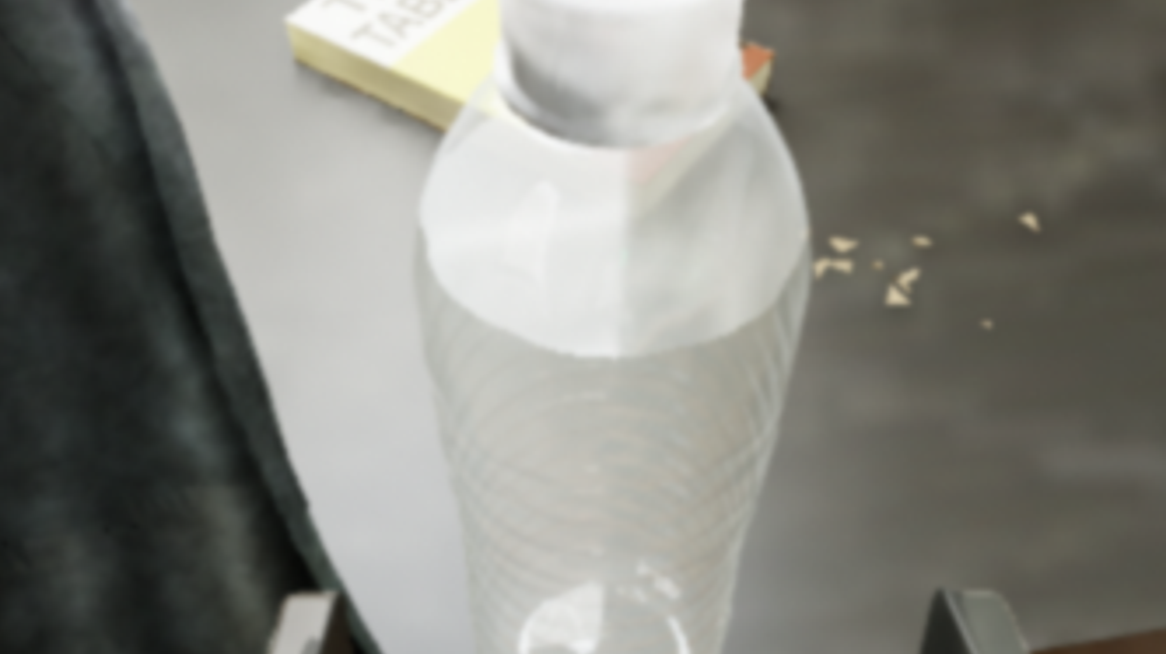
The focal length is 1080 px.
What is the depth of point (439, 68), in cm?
40.4
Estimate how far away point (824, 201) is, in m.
0.388
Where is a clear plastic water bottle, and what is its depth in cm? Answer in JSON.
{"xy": [684, 309], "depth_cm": 14.0}
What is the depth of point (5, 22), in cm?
16.0
